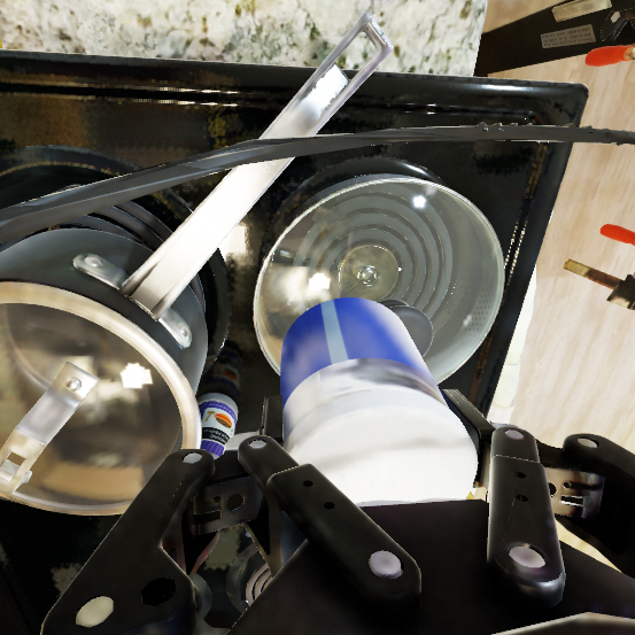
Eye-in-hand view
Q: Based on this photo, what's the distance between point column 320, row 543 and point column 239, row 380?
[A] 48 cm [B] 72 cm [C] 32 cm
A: [C]
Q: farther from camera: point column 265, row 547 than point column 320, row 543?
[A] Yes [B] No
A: [A]
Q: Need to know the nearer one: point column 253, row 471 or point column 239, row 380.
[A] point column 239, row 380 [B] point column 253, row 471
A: [B]
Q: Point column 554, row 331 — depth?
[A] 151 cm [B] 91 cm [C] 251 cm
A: [A]
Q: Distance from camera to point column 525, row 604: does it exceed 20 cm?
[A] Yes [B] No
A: [B]
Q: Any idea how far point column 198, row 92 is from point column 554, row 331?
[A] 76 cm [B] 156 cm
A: [B]
